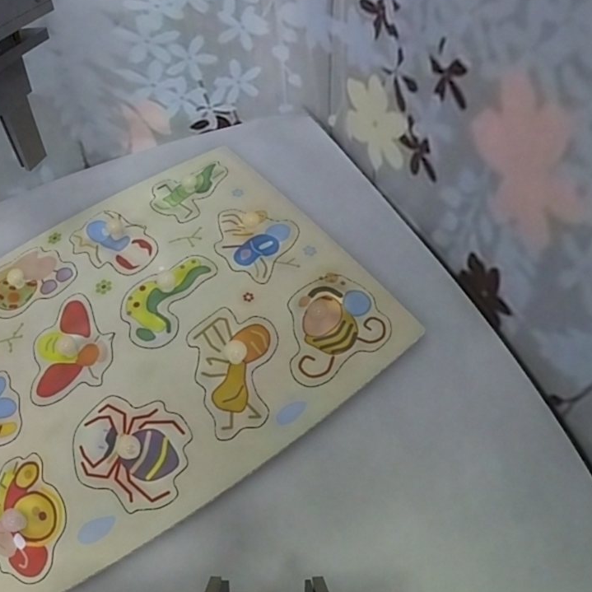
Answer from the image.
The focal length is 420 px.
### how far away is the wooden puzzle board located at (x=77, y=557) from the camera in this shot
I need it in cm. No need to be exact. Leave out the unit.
16

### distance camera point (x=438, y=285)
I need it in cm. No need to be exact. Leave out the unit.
28

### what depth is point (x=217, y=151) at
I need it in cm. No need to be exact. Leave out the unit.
34

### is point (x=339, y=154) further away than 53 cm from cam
No.

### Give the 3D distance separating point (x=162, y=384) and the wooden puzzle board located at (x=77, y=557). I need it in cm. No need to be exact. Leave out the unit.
11

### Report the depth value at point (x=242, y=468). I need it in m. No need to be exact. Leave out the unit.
0.20

